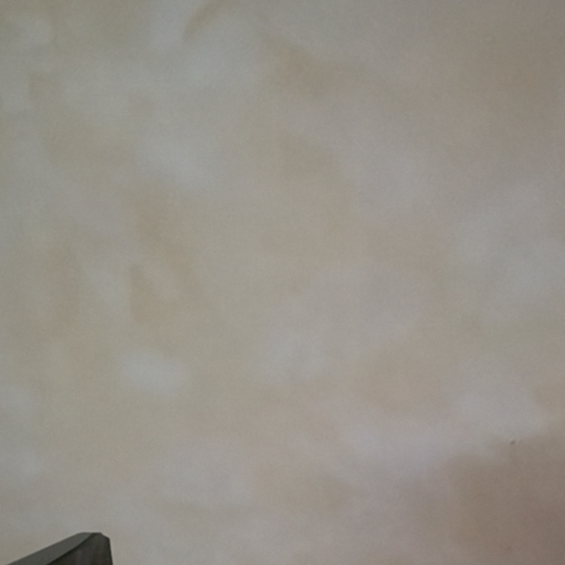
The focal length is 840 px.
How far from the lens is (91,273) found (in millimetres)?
189

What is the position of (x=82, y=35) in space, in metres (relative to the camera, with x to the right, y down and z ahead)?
(-0.039, -0.048, 0.169)

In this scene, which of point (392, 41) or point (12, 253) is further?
point (12, 253)

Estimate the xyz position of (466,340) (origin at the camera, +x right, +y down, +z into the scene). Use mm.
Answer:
(41, 13, 183)

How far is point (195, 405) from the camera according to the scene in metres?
0.199

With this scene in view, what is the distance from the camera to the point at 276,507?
0.682 feet

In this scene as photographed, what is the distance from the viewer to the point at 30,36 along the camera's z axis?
0.170m

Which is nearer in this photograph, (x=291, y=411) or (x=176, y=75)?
(x=176, y=75)

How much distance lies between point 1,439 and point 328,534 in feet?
0.283

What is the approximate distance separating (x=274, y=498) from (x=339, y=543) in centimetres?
2.1

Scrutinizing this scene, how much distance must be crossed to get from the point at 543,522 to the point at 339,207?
0.307 ft

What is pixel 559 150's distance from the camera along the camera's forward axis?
0.542 ft

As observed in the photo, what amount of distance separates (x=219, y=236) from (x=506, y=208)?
0.061 m

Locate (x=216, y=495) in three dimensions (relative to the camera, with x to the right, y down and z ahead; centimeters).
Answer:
(-1.7, 5.4, 20.9)

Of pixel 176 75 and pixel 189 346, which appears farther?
pixel 189 346

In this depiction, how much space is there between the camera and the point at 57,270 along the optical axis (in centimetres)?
19.0

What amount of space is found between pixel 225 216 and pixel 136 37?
0.129 feet

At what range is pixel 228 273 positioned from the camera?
18.5 centimetres

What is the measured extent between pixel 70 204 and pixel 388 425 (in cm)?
8.8

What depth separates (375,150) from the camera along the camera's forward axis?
0.557 feet

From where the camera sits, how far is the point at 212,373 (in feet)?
0.640
